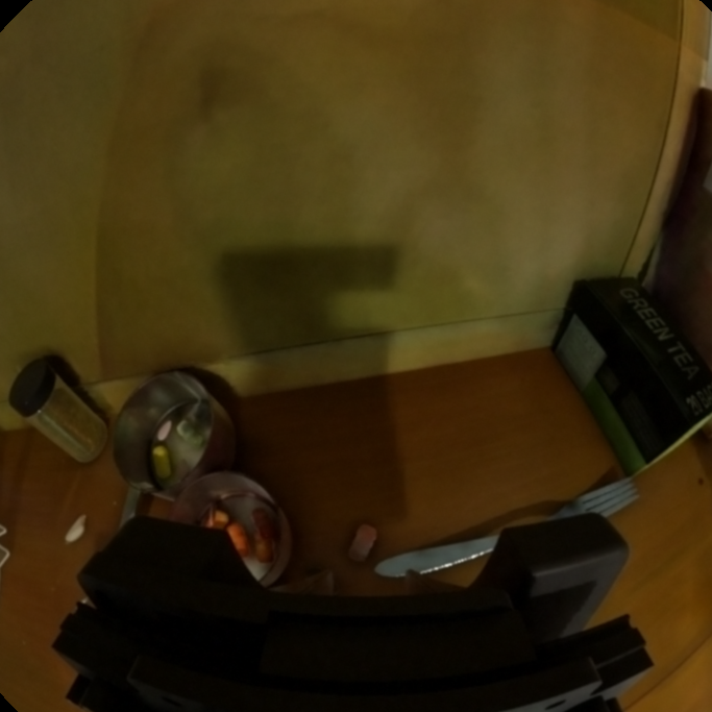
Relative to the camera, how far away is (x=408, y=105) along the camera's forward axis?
129 mm

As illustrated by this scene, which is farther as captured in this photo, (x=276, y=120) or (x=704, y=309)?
(x=704, y=309)

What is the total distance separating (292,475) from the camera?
0.694ft

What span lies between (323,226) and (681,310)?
283 mm

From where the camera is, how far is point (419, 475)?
0.21m

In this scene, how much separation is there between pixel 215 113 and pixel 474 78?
0.12 metres

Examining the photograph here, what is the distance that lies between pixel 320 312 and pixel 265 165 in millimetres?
97

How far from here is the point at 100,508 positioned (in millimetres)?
190

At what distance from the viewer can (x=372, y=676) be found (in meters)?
0.02

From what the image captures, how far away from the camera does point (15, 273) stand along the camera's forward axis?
136 mm

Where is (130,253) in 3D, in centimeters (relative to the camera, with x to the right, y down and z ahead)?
(-12.6, -5.7, 15.5)

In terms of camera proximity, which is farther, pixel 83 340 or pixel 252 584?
pixel 83 340

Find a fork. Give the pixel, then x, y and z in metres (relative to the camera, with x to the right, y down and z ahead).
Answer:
[469,549], at (0.066, 0.113, 0.167)

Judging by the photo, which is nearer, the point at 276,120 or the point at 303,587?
the point at 303,587

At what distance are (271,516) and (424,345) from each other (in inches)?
6.24

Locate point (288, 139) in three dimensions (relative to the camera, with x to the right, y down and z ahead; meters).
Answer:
(-0.032, -0.101, 0.134)

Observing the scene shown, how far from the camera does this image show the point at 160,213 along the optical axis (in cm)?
14.5

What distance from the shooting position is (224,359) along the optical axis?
222mm
